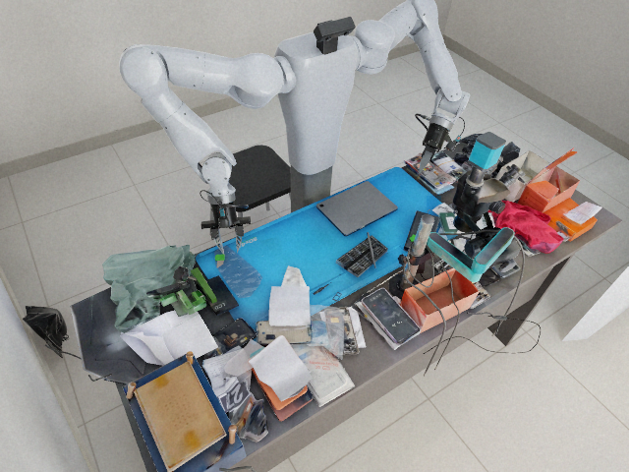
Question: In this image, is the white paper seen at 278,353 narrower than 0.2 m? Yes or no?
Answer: yes

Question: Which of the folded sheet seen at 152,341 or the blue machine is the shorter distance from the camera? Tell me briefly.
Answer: The blue machine, I think.

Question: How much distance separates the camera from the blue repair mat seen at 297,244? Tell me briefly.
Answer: 1.44 m or so.

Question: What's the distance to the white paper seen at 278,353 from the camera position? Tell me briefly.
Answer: Depth: 1.13 m.

